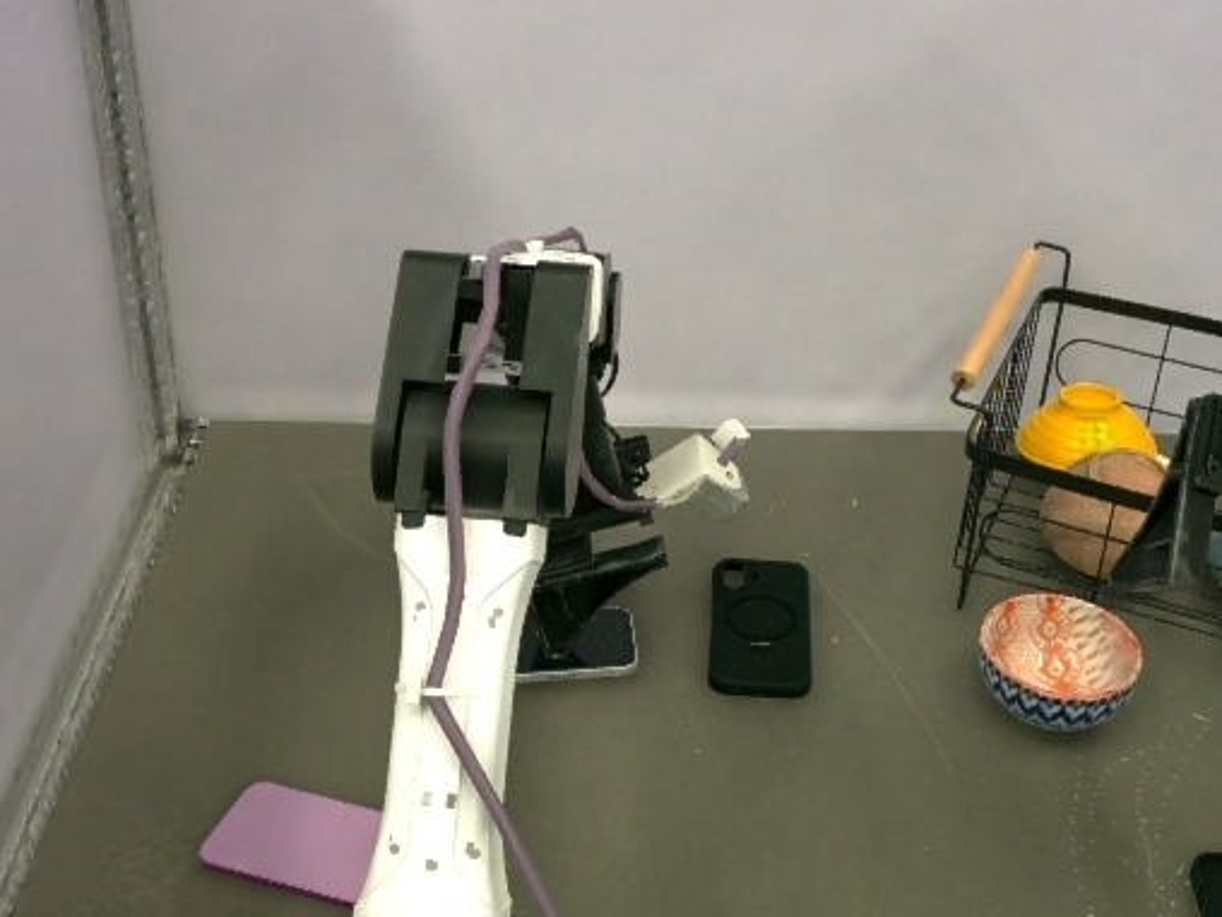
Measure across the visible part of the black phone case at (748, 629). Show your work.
Actual span ≈ 7.7 cm
Opposite edges: (710, 629), (812, 629)
Apparent span = 812 - 710 = 102 px
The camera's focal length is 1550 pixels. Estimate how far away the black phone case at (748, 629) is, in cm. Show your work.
Depth = focal length · actual span / apparent span = 1550 · 7.7 / 102 = 117.0 cm
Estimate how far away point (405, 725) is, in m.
0.702
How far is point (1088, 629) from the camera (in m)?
1.154
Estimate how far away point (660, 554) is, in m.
1.018
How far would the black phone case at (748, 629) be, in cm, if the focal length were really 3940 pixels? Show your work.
Depth = focal length · actual span / apparent span = 3940 · 7.7 / 102 = 297.4 cm
